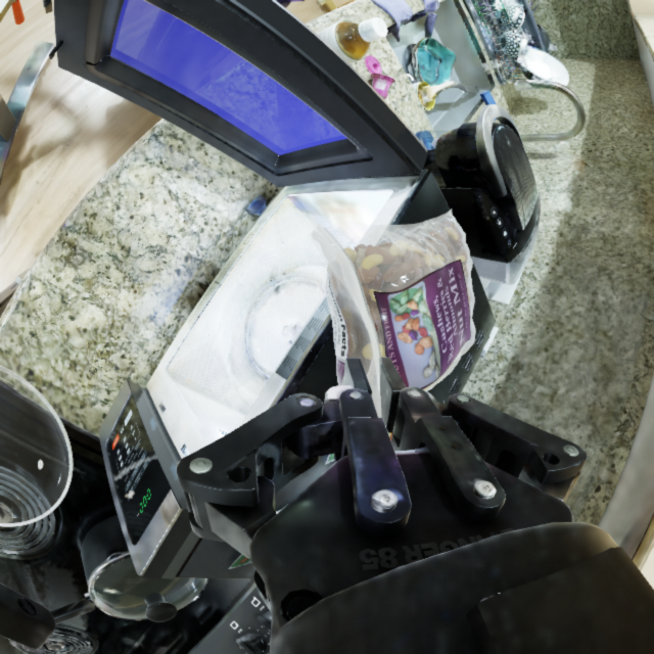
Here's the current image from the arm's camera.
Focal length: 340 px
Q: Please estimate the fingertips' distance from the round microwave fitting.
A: 339 millimetres
